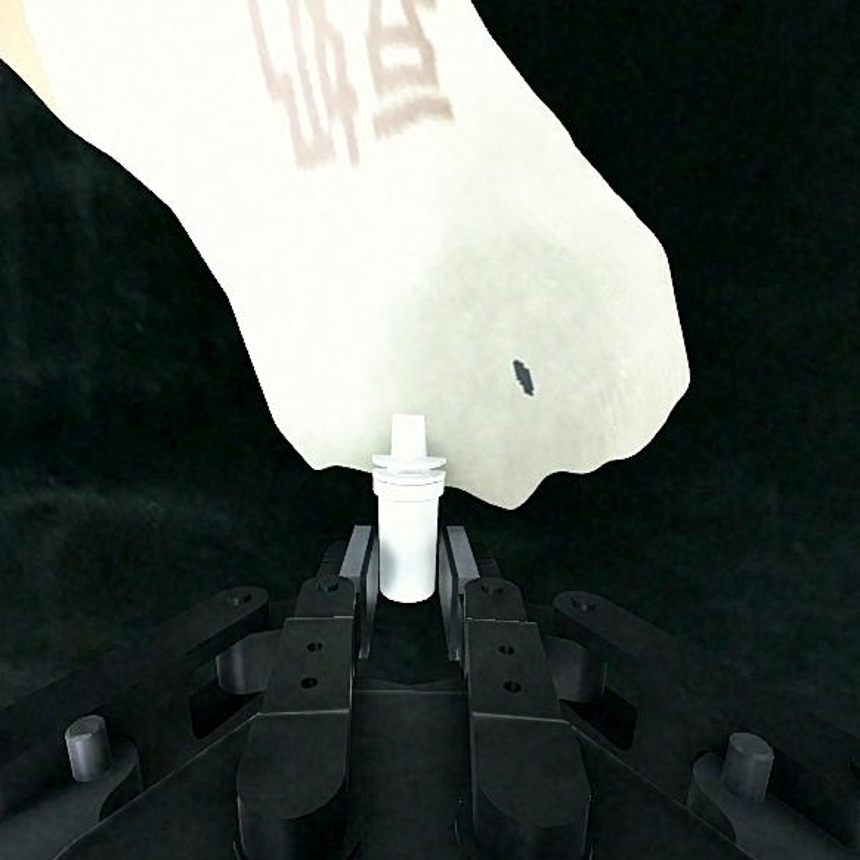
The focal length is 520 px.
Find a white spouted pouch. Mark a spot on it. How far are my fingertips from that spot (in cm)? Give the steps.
Where the fingertips would meet: at (409, 566), depth: about 15.3 cm
White spouted pouch: at (506, 291), depth: about 12.8 cm
Forward = object depth - fingertip depth = 12.8 - 15.3 = -2.5 cm
Right of the fingertips: about 2.3 cm
Down from the fingertips: about -7.2 cm
Total distance = sqrt(forward^2 + right^2 + down^2) = sqrt((-2.5)^2 + 2.3^2 + (-7.2)^2) = 8.0 cm
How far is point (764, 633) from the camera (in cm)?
20.1
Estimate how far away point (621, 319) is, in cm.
13.3
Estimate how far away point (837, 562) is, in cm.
19.2
